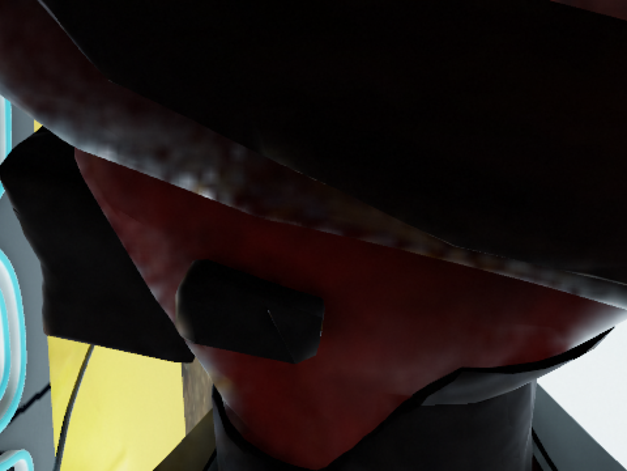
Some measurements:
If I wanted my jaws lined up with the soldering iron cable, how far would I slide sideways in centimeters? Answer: Left by 19.0 cm.
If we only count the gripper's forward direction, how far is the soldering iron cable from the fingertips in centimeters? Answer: 18.5 cm.
